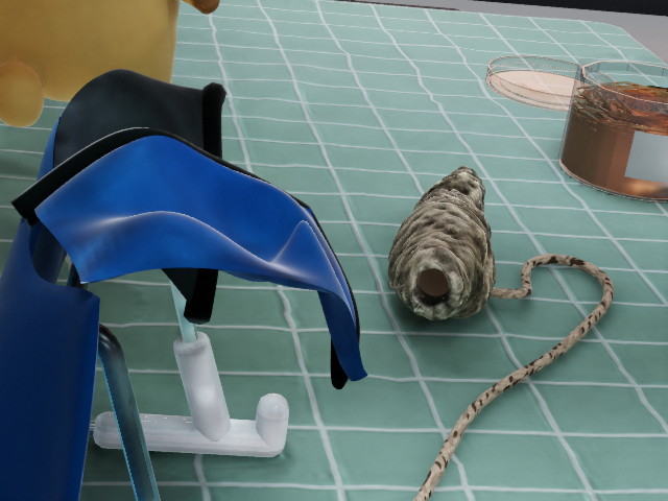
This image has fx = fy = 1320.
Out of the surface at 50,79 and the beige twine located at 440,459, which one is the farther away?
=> surface at 50,79
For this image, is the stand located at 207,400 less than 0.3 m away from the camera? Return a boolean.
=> False
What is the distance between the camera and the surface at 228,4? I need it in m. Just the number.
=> 1.031
